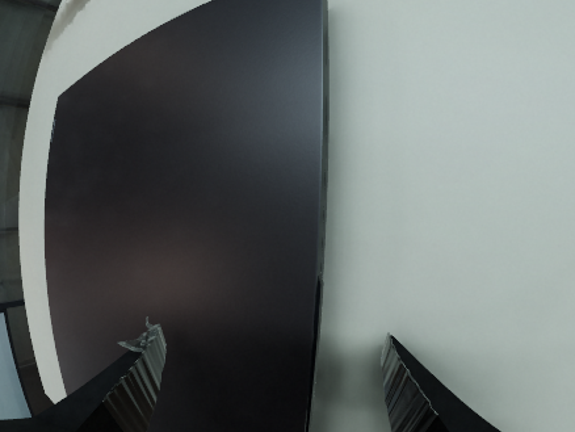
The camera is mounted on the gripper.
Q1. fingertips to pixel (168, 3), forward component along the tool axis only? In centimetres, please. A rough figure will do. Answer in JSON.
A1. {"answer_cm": 15}

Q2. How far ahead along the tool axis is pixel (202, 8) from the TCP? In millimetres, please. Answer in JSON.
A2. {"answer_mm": 79}

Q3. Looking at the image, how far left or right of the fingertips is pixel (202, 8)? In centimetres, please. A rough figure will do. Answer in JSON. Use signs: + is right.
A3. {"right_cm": -4}

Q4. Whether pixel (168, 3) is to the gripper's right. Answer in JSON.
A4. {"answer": false}

